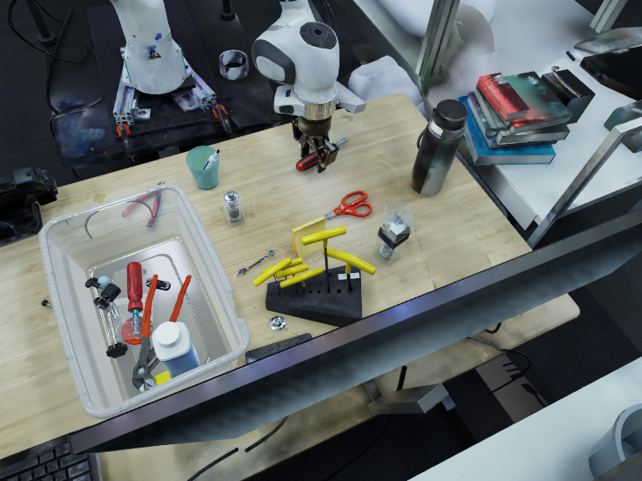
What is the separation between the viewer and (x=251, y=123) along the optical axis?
4.333 ft

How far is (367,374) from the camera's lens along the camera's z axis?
0.50m

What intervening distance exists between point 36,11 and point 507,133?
1.34 metres

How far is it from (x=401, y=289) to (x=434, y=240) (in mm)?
155

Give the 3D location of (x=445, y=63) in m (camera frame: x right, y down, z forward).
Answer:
(0.356, -0.506, 1.354)

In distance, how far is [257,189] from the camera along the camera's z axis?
3.687 ft

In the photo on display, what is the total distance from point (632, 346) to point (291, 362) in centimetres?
189.4

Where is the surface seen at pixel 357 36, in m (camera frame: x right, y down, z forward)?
(0.217, -1.217, 2.815)

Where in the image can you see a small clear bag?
(119, 327)

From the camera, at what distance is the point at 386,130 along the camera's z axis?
125.9 centimetres

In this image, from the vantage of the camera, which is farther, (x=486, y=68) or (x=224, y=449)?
(x=486, y=68)

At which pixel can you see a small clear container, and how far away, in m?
(231, 212), 1.023 m

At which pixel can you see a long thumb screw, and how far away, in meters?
[120, 351], 0.870 meters

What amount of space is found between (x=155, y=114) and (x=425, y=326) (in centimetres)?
108.2

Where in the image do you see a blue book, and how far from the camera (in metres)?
(519, 154), 1.195 metres

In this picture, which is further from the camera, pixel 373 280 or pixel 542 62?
pixel 542 62

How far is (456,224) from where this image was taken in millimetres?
1101

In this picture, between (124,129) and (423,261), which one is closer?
(423,261)

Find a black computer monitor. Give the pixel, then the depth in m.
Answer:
[384, 341], 0.452 m

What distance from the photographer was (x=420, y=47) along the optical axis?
148.0 centimetres

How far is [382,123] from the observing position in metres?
1.27

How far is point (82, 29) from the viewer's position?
1488mm

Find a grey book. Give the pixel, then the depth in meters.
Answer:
(534, 135), 1.167 meters
